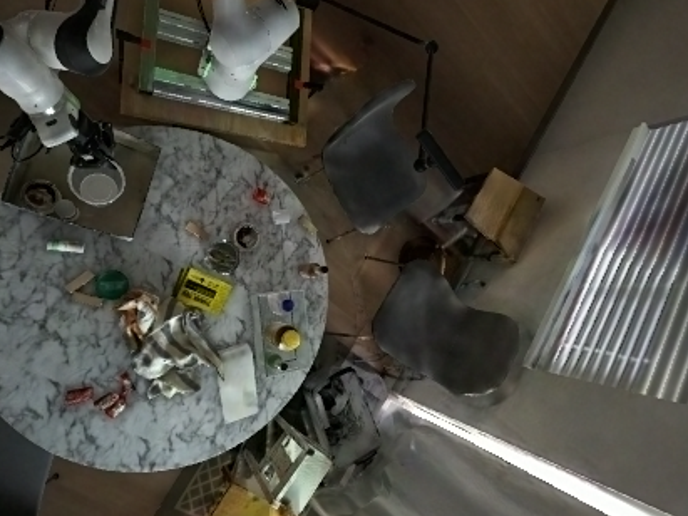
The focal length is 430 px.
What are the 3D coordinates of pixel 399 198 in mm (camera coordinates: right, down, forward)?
(263, -283, 2070)

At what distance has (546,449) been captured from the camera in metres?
1.670

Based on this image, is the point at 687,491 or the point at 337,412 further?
the point at 337,412

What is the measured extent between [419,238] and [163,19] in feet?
5.768

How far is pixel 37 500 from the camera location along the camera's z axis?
138.5 cm

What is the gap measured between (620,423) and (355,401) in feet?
4.039

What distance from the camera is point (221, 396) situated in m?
1.372

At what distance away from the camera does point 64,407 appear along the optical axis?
118.2 centimetres

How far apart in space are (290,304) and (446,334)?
1100mm

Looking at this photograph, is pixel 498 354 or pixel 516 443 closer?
pixel 516 443

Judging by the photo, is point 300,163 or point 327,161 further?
point 300,163

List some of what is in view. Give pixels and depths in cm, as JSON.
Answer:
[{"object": "chair", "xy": [446, 330], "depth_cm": 218.2}, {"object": "wooden step", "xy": [479, 216], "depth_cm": 248.9}, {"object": "snack bag", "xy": [139, 302], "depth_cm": 120.1}, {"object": "clear cup", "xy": [92, 193], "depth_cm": 109.3}]

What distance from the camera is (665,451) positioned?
4.561ft

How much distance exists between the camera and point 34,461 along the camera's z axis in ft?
4.560

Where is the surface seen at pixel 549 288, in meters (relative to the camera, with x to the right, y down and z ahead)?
(1.015, 0.152, 2.159)

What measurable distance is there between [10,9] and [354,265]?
191.0 centimetres

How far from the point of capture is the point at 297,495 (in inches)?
78.00

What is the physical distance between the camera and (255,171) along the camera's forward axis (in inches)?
57.00
